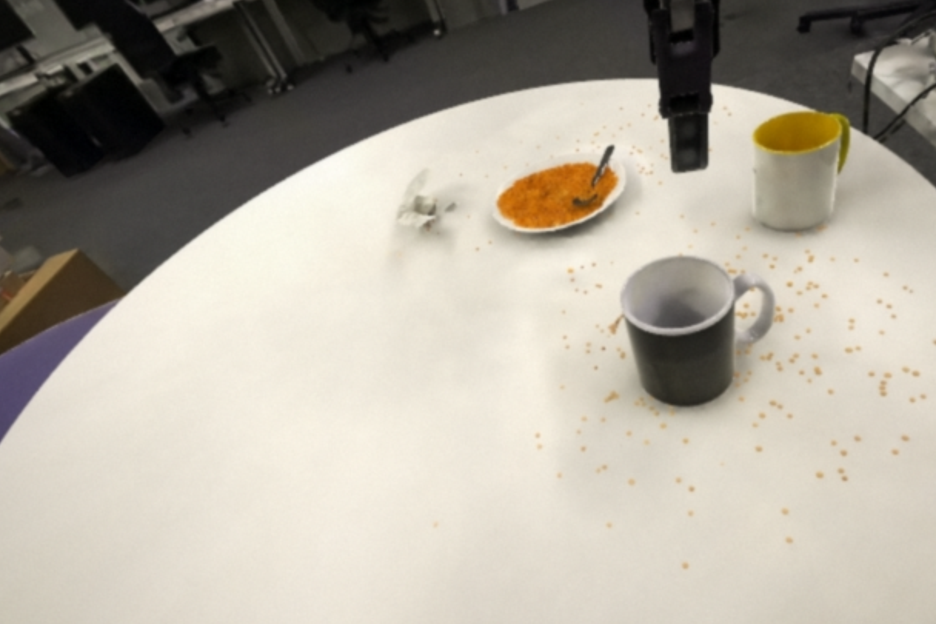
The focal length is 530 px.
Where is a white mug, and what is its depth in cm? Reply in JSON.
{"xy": [793, 140], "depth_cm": 58.6}
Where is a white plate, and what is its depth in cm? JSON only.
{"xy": [558, 161], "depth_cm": 80.2}
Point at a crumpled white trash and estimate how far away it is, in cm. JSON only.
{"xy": [414, 205], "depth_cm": 80.0}
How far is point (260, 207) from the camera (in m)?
1.026
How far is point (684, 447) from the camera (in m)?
0.440
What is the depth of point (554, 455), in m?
0.468
